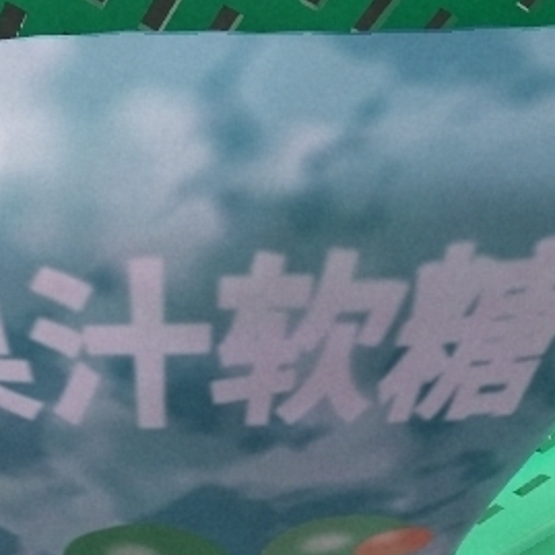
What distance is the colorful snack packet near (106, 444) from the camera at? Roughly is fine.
Approx. 0.07 meters

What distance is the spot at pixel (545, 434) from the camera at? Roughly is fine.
Approx. 0.08 meters

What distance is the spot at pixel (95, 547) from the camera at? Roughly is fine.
Approx. 0.09 meters

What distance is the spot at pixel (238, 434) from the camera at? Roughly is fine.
Approx. 0.07 meters

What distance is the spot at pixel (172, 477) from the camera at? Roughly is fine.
Approx. 0.08 meters

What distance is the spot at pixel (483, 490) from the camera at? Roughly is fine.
Approx. 0.09 meters

